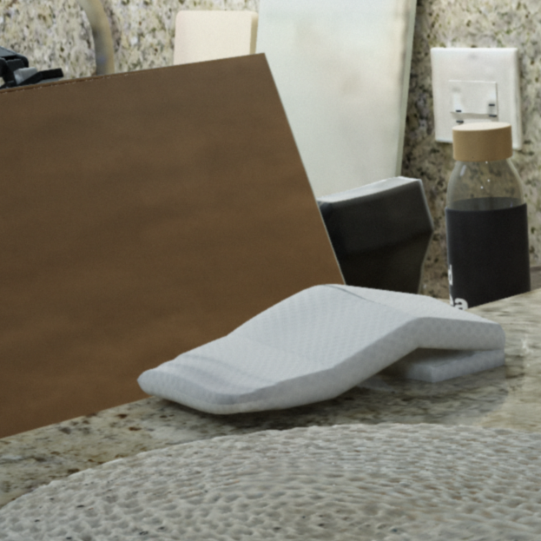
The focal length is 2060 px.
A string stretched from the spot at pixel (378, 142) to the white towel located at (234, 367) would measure 2.8 ft.
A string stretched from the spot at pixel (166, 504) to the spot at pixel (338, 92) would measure 3.7 ft.
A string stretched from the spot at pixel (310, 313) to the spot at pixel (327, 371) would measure 0.3 ft.
